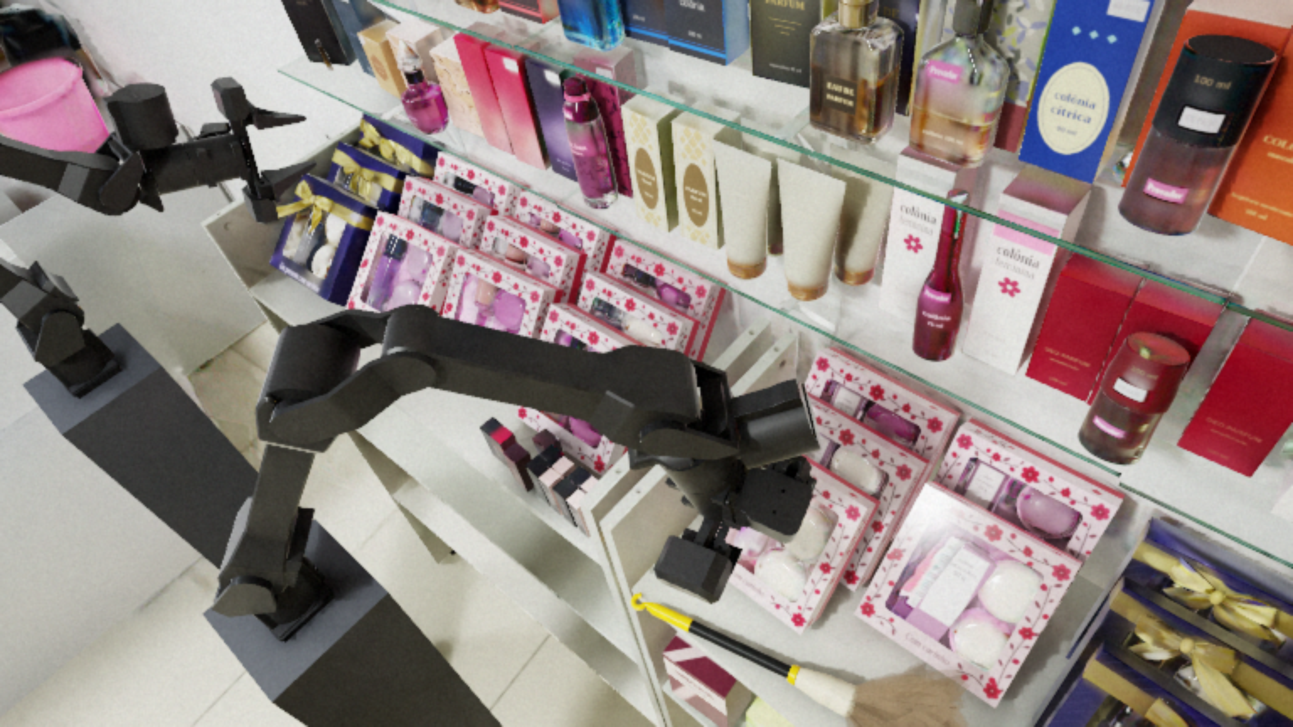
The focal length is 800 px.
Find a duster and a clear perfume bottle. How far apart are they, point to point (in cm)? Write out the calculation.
Duster: pixel (945, 692), depth ≈ 77.8 cm
Clear perfume bottle: pixel (948, 73), depth ≈ 57.2 cm
Difference across the image ≈ 53.0 cm
Depth difference = 77.8 − 57.2 = 20.6 cm
Straight-line distance = √(difference across the image² + depth difference²) = √(53.0² + 20.6²) = 56.9 cm
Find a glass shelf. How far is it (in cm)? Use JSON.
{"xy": [1027, 409], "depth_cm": 71.5}
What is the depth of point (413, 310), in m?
0.542
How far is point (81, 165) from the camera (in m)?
0.934
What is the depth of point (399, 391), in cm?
54.3
